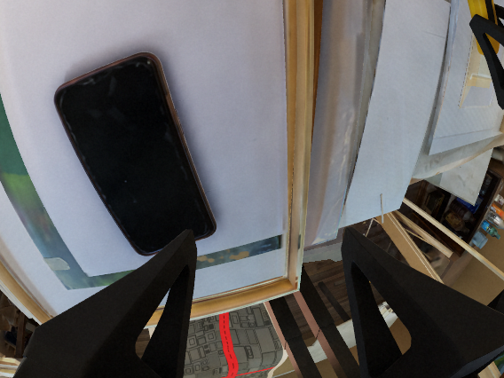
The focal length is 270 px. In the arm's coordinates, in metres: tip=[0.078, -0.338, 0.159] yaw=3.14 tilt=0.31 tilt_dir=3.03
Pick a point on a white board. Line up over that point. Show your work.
White board: at (388, 143)
Spot straight below the gripper: (224, 143)
Error right in the picture ≈ 0.179 m
Error up in the picture ≈ -0.038 m
Picture right, in the arm's axes = (cos(yaw), sin(yaw)) = (cos(3.14), sin(3.14)) = (-1.000, 0.002)
Picture up, in the arm's axes = (-sin(yaw), cos(yaw)) = (-0.002, -1.000)
Move = error right × picture right + error up × picture up = 0.179 × (-1.000, 0.002) + (-0.038) × (-0.002, -1.000) = (-0.179, 0.038) m
Target = tip + move = (0.078, -0.338) + (-0.179, 0.038) = (-0.101, -0.300) m
Distance to move = √((-0.179)² + 0.038²) = 0.183 m
Lined up before the move (within 0.02 m)? 0.183 ≥ 0.02, so no
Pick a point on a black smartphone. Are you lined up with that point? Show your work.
Black smartphone: at (132, 124)
Spot straight below the gripper: (224, 143)
Error right in the picture ≈ -0.059 m
Error up in the picture ≈ 0.028 m
Picture right, in the arm's axes = (cos(yaw), sin(yaw)) = (cos(3.14), sin(3.14)) = (-1.000, 0.002)
Picture up, in the arm's axes = (-sin(yaw), cos(yaw)) = (-0.002, -1.000)
Move = error right × picture right + error up × picture up = -0.059 × (-1.000, 0.002) + 0.028 × (-0.002, -1.000) = (0.059, -0.028) m
Target = tip + move = (0.078, -0.338) + (0.059, -0.028) = (0.137, -0.366) m
Distance to move = √(0.059² + (-0.028)²) = 0.065 m
Lined up (within 0.02 m)? 0.065 ≥ 0.02, so no
